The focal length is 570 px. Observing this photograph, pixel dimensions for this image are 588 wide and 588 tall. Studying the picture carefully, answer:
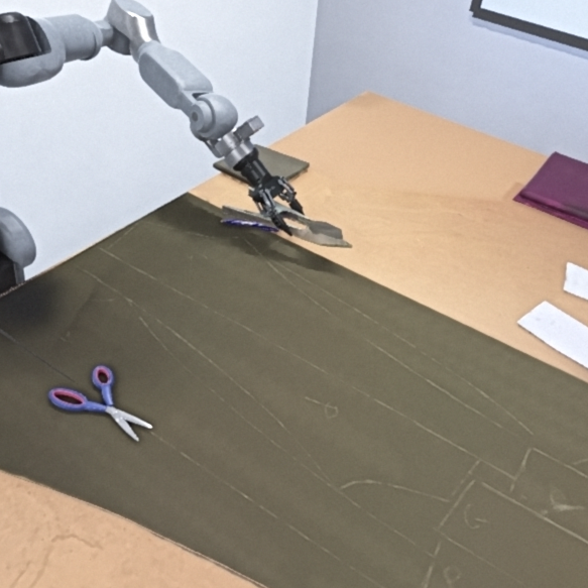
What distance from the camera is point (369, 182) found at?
160.6 cm

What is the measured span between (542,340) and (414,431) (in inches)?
15.76

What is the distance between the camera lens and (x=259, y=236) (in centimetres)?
136.3

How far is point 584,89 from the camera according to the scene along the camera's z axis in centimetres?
243.8

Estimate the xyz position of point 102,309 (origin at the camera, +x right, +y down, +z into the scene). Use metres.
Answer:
(-0.367, 0.031, 1.141)

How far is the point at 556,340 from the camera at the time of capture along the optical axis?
1172mm

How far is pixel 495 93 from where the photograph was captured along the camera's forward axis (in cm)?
267.1

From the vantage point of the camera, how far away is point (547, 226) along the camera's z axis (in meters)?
1.515

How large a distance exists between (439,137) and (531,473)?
1247 mm

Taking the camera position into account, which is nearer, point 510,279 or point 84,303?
point 84,303

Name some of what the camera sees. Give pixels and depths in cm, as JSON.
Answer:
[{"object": "metal spring clamp", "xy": [333, 235], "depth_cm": 126.1}]

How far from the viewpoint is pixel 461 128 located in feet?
6.354

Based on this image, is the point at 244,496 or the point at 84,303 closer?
the point at 244,496

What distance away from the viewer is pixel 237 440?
93.7 cm

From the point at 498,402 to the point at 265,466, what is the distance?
1.477ft

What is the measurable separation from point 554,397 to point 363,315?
40.5 cm

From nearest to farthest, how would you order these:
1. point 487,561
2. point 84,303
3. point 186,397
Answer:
point 487,561
point 186,397
point 84,303

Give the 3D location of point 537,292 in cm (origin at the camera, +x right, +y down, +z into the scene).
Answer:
(56.9, -0.2, 129.3)
